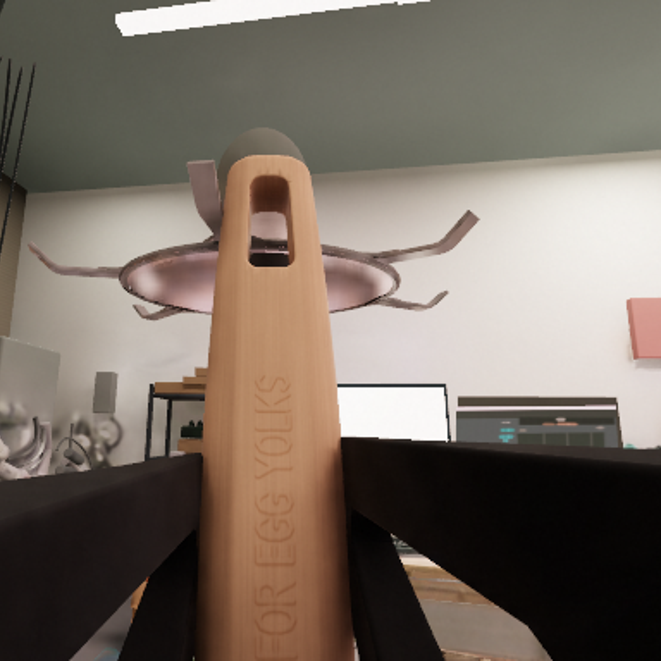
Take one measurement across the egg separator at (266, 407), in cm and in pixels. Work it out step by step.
True size ≈ 2.2 cm
Edges: (205, 407), (339, 407)
Size in pixels = 339 - 205 = 134 px
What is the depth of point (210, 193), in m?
0.094
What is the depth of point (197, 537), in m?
0.073
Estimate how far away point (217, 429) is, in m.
0.078
